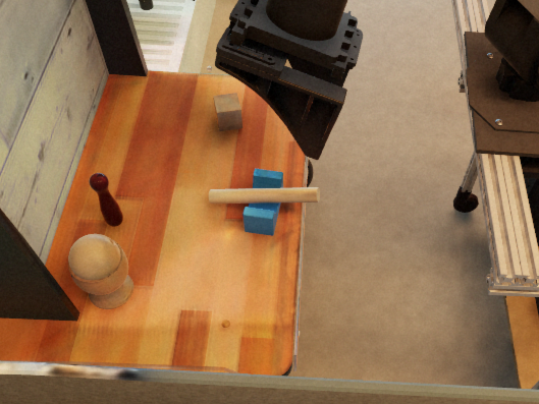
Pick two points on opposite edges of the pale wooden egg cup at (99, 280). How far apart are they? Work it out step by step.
Physical size ≈ 4.3 cm
Edge pixels: (82, 289), (128, 268)
Size in pixels = √((128 - 82)² + (289 - 268)²) = 51 px
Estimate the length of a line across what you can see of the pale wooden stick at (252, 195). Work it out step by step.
Physical size ≈ 11.7 cm
Edge pixels: (209, 196), (319, 194)
Size in pixels = √((319 - 209)² + (196 - 194)²) = 110 px
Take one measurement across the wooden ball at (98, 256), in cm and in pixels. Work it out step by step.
Physical size ≈ 4.1 cm
Edge pixels: (68, 256), (119, 256)
Size in pixels = 119 - 68 = 51 px
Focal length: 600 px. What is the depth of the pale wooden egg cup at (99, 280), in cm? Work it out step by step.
Distance = focal length · physical size / size in pixels = 600 · 4.3 / 51 = 50.6 cm
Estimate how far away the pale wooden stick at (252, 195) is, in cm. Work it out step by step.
Distance = focal length · physical size / size in pixels = 600 · 11.7 / 110 = 63.8 cm
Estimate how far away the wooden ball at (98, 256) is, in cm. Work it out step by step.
Distance = focal length · physical size / size in pixels = 600 · 4.1 / 51 = 48.2 cm
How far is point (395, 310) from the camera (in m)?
1.184
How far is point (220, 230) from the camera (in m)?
0.617
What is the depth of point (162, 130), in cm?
68.9
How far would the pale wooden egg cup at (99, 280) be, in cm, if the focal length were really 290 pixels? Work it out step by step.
Distance = focal length · physical size / size in pixels = 290 · 4.3 / 51 = 24.5 cm
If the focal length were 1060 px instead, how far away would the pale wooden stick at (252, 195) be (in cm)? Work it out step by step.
Distance = focal length · physical size / size in pixels = 1060 · 11.7 / 110 = 112.7 cm
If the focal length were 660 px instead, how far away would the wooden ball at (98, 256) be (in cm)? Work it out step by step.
Distance = focal length · physical size / size in pixels = 660 · 4.1 / 51 = 53.1 cm
